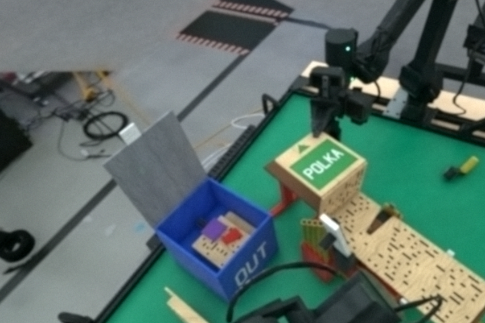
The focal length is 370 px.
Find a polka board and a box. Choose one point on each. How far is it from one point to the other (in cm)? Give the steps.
Polka board: pixel (311, 167), depth ≈ 65.1 cm
Box: pixel (151, 154), depth ≈ 68.1 cm
Difference across the image ≈ 29.2 cm
Depth difference = 68.1 - 65.1 = 3.0 cm
Total distance = √(difference across the image² + depth difference²) = √(29.2² + 3.0²) = 29.4 cm
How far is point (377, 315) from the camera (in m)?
0.31
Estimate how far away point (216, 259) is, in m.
0.75
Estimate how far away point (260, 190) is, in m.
0.94
